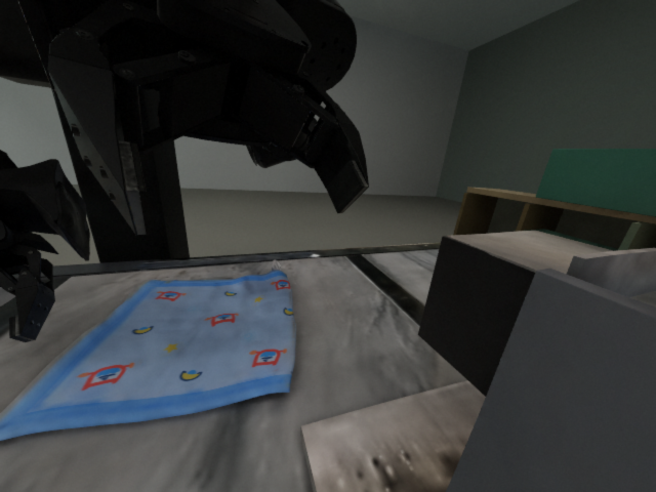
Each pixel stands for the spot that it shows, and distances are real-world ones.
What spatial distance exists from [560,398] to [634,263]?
0.235ft

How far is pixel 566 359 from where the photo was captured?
6.6 centimetres

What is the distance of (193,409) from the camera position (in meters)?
0.225

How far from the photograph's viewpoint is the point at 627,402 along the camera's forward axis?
55 mm

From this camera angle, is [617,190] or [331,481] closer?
[331,481]

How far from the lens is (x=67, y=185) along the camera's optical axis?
0.292m

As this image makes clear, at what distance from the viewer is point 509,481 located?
0.081m

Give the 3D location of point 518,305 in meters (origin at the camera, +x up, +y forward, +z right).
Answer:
(-0.036, 0.141, 0.114)

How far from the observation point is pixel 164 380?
0.250 meters

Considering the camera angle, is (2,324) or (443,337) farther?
(2,324)

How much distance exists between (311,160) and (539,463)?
6.88 inches

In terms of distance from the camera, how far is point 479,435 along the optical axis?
0.306ft

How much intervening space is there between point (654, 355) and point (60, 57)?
0.575ft

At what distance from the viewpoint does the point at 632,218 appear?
106.2cm

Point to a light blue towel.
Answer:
[235, 329]

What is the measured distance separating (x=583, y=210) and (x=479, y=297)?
5.336 feet

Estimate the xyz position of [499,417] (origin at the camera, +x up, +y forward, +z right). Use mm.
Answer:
(-62, 85, 62)

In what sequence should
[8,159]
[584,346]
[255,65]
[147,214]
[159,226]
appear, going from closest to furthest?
[584,346], [147,214], [255,65], [8,159], [159,226]
